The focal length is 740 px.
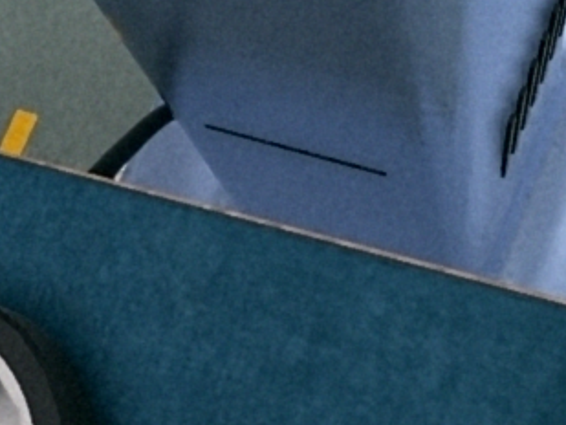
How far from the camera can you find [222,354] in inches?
10.11

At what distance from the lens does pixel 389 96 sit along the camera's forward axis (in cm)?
41.3

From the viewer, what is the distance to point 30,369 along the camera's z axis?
0.785 ft

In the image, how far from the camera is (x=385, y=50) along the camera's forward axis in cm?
37.1

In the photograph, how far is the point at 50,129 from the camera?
129.5cm

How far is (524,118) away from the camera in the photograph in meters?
0.65

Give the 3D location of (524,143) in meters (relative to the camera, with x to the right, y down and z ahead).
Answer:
(0.210, -0.056, 0.721)

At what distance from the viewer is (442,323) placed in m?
0.25

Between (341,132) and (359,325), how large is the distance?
24.7 centimetres

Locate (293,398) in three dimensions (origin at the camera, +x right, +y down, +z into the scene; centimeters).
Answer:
(0.2, 6.3, 24.6)

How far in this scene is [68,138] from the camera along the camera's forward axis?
4.197 ft

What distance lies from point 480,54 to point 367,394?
252 millimetres

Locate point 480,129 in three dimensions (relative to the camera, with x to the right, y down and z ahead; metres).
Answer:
(0.121, -0.049, 0.507)

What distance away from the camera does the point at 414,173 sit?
1.642ft
